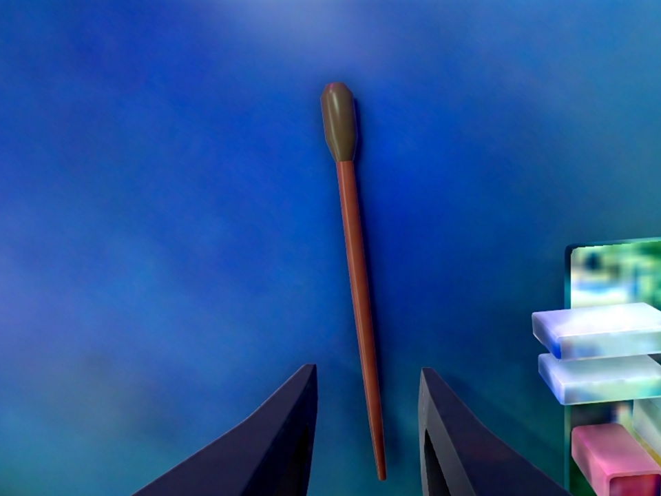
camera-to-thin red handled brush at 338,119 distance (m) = 0.114
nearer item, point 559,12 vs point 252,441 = point 252,441
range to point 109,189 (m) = 0.133
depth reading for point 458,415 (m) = 0.080
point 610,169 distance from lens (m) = 0.116
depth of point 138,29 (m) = 0.123
